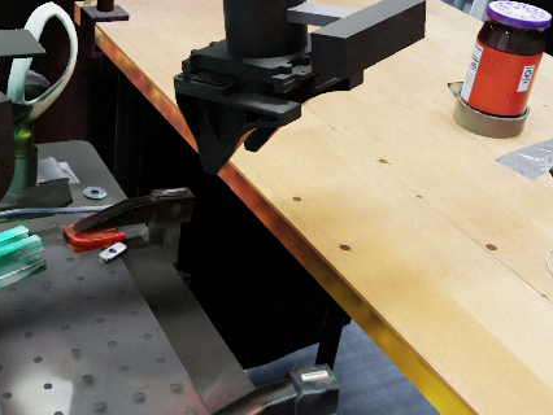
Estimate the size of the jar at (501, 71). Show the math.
Real span: about 9.8 cm
Edges: (489, 116), (515, 27)
Span in pixels = sqrt((515 - 489)^2 + (116 - 27)^2) = 93 px
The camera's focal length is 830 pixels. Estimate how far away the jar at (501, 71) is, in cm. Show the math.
Distance from the camera = focal length * real span / span in pixels = 830 * 9.8 / 93 = 87.5 cm
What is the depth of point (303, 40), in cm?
56.1
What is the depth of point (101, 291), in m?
0.613
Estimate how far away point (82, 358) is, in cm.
54.9
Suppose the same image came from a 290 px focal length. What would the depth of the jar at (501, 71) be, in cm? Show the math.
Distance from the camera = focal length * real span / span in pixels = 290 * 9.8 / 93 = 30.6 cm
